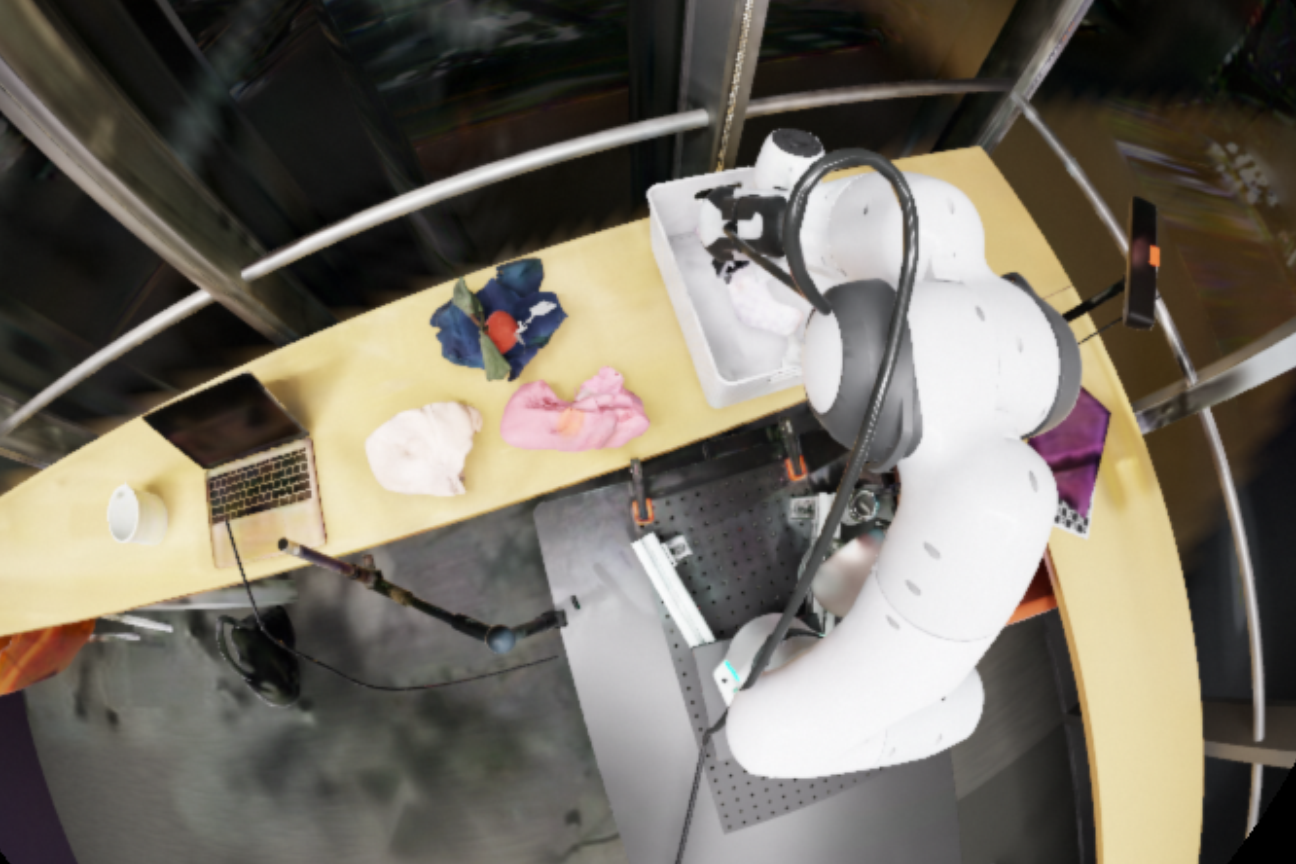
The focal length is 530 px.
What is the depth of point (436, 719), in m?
1.390
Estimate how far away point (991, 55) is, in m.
1.031
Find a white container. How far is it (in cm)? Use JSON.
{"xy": [139, 510], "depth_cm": 77.7}
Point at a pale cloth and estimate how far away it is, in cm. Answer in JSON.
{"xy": [438, 438], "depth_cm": 82.3}
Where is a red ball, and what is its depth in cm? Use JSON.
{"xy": [504, 335], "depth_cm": 88.1}
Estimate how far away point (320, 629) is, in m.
1.479
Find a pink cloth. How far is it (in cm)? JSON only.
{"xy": [615, 421], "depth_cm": 84.3}
